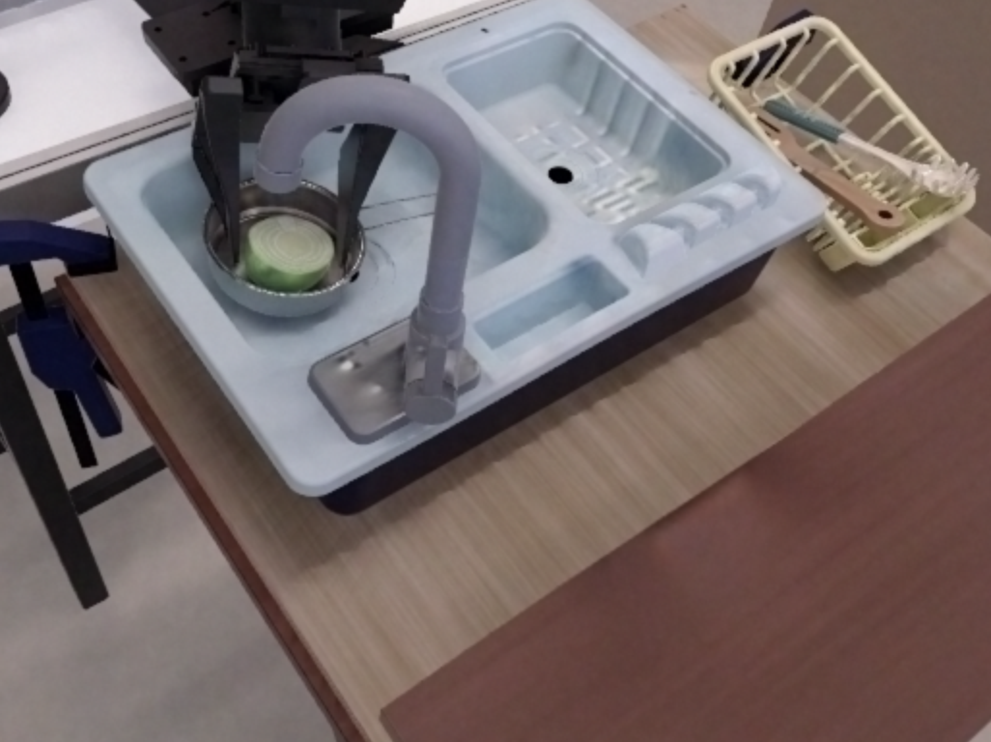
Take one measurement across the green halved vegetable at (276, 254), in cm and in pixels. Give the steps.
True size: about 5.4 cm
Opposite edges: (245, 254), (334, 254)
Size in the image = 334 - 245 = 89 px
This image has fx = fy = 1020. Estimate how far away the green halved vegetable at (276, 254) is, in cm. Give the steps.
Depth = focal length * true size / size in the image = 1020 * 5.4 / 89 = 61.9 cm
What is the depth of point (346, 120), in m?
0.397
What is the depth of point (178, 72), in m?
0.736
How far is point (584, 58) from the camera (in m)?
0.741
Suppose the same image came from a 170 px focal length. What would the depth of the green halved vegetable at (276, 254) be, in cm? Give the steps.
Depth = focal length * true size / size in the image = 170 * 5.4 / 89 = 10.3 cm
